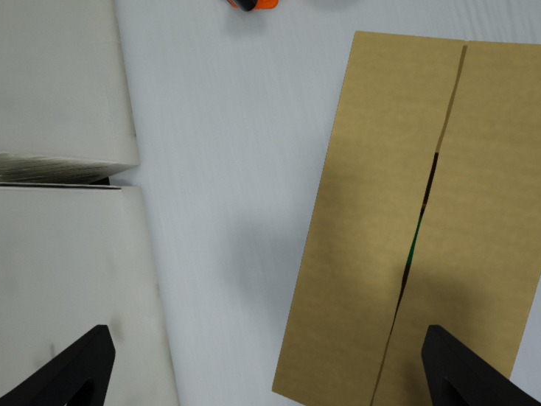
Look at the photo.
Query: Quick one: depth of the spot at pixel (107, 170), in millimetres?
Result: The camera is 396 mm from the spot at pixel (107, 170).
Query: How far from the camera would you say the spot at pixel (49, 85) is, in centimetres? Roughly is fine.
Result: Looks like 33 cm.
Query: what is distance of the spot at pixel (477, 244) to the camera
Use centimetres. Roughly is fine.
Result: 17 cm from the camera.
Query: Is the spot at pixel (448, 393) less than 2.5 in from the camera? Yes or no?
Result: no
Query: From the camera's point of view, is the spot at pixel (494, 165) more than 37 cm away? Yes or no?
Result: no
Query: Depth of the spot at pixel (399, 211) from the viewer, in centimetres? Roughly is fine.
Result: Approximately 19 cm.
